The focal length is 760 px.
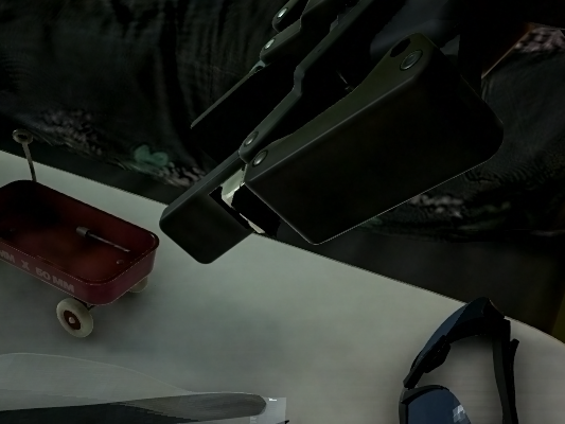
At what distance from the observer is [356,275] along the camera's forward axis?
0.44 meters

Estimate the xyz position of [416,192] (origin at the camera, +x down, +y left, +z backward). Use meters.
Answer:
(-0.005, -0.031, -0.179)

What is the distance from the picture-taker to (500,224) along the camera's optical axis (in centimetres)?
80.1

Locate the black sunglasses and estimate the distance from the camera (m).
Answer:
(415, 403), 0.333 m

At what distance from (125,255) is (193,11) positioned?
21.53 inches

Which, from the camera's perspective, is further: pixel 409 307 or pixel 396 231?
pixel 396 231

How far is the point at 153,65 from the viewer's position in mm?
893

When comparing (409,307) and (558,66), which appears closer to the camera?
(409,307)

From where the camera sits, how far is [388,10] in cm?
20.0

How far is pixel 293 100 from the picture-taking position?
207mm

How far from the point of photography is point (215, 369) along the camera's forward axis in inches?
14.49

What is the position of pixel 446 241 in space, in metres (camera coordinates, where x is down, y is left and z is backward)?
(0.032, -0.178, -0.833)

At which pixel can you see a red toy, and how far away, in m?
(4, 217), 0.416 m

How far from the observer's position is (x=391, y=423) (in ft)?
1.14

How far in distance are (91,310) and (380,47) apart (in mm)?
254

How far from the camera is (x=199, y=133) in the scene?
27.8 centimetres

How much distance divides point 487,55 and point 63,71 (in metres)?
0.81

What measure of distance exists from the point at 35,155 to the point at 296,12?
2.404 feet
